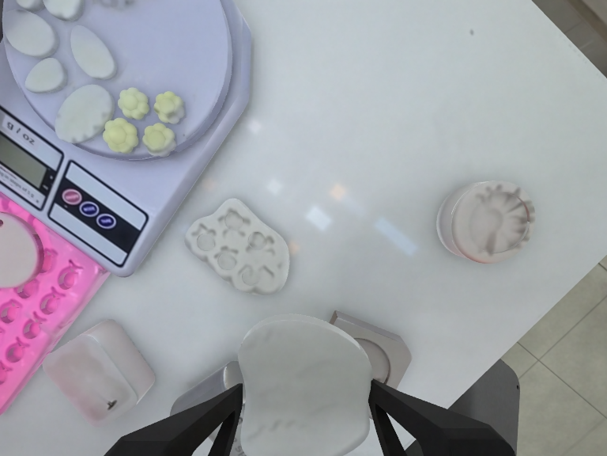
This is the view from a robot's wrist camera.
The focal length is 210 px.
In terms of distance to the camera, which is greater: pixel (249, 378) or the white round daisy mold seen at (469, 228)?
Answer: white round daisy mold seen at (469, 228)
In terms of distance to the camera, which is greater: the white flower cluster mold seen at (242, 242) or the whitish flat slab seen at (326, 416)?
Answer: white flower cluster mold
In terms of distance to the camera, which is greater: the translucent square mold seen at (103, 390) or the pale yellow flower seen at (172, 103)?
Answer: translucent square mold
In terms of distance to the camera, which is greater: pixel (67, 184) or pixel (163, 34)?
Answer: pixel (67, 184)
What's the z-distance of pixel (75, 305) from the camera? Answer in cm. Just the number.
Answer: 18.0
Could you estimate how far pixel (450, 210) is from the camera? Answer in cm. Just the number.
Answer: 16.4
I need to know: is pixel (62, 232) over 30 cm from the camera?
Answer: no
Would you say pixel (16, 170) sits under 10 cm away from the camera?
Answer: no
